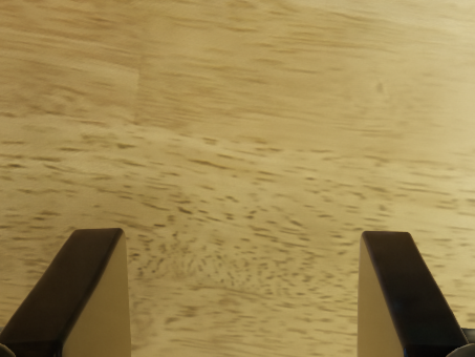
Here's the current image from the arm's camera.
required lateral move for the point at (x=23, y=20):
left
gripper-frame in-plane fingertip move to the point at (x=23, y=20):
100 mm left and 22 mm up
